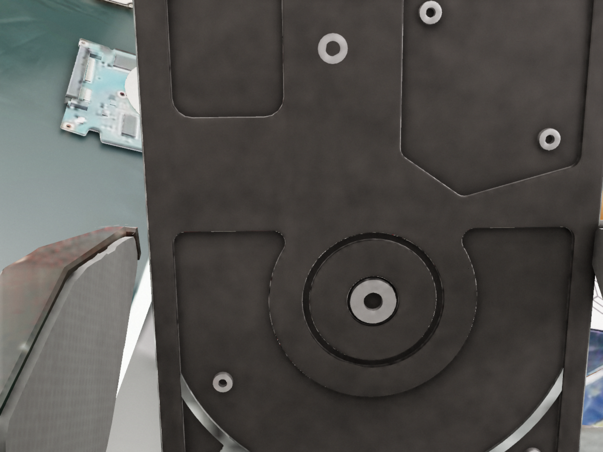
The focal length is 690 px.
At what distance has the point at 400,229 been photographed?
0.106m

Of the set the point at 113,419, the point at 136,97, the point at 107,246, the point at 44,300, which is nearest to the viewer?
the point at 44,300

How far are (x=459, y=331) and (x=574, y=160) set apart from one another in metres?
0.032

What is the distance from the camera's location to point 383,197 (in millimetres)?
105

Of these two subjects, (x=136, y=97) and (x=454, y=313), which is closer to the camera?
(x=454, y=313)

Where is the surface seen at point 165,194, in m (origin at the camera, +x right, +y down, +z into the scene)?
(-0.021, -0.005, 0.105)

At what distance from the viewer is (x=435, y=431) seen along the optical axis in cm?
11.5

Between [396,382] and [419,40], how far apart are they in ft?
0.176

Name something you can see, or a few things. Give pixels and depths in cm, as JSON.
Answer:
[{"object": "blue drive circuit board", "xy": [110, 69], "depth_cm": 34.7}]

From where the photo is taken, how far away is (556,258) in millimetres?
108

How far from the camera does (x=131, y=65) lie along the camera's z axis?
0.355 m

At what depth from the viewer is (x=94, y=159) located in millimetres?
303

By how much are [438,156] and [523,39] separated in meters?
0.021

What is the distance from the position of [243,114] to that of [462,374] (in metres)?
0.054

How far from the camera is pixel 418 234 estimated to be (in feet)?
0.349

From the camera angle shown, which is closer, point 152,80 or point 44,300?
point 44,300

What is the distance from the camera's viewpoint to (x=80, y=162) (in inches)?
11.72

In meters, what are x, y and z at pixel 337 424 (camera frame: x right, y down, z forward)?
(0.006, 0.033, 0.115)
